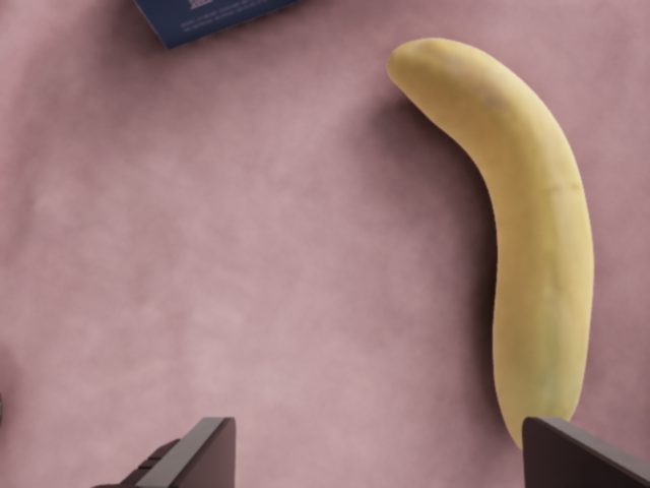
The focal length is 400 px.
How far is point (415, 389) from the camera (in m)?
0.192
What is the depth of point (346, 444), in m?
0.187
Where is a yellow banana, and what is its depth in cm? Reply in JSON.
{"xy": [479, 108], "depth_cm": 17.3}
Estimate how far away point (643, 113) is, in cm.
21.0
